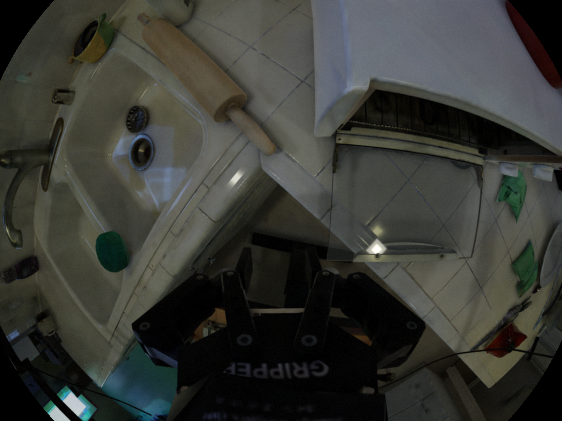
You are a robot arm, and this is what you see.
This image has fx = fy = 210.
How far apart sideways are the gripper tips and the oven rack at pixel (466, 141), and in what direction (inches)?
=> right by 10.0 inches
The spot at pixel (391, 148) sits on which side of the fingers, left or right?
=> right
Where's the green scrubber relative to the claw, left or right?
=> left
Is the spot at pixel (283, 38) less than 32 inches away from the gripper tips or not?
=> yes
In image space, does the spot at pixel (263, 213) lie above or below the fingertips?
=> above
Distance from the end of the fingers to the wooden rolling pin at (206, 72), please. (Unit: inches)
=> about 10.4 inches
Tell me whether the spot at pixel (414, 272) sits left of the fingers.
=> no
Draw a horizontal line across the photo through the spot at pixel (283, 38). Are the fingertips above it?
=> no
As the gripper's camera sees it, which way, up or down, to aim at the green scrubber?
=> down
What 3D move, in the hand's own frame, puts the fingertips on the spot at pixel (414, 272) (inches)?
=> right by 9.4 inches, then down by 4.2 inches, then forward by 4.7 inches
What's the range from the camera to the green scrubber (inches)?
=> about 14.4 inches
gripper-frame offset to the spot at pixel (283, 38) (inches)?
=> right by 0.2 inches, then up by 11.2 inches, then forward by 6.9 inches
